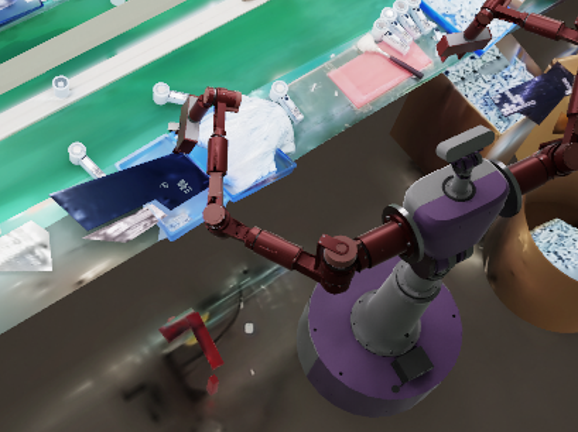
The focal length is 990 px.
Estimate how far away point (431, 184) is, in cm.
269.5
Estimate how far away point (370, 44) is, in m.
3.45
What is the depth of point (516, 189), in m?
2.73
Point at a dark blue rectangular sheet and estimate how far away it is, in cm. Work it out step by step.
Position in the image: (120, 198)
Edges: (70, 215), (203, 171)
Size in the image = √((203 - 70)² + (215 - 171)²) = 140 px
True size ≈ 44.5 cm
Distance from the camera = focal length · true size / size in the image = 990 · 44.5 / 140 = 314.7 cm
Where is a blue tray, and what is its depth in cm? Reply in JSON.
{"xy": [281, 158], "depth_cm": 324.6}
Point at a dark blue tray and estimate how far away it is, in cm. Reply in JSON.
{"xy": [3, 20], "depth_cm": 338.3}
